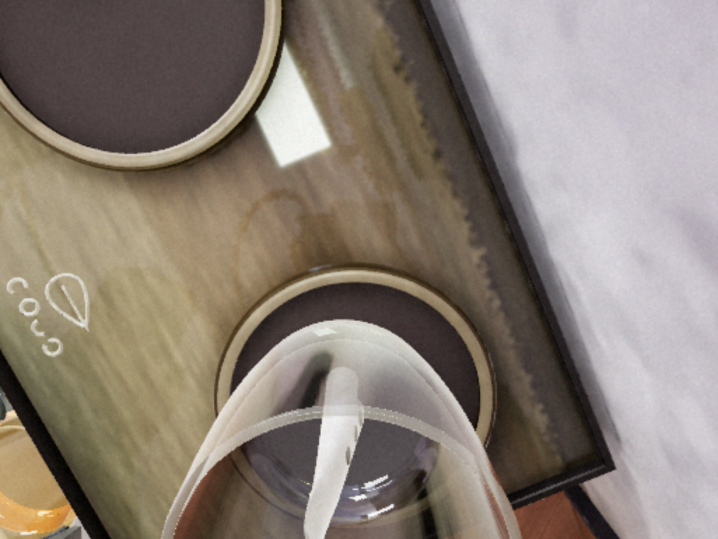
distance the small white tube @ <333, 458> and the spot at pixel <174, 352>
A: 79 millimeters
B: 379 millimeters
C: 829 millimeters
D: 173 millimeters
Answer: A
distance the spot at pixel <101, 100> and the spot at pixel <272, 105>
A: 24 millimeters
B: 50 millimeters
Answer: B
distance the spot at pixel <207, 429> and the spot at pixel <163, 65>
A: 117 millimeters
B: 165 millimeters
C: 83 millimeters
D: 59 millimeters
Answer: A
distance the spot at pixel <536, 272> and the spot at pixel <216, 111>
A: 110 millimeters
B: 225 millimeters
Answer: A
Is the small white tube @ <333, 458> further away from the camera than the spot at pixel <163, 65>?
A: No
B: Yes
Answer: A
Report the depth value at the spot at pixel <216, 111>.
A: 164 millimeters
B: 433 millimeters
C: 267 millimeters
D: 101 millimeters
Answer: A
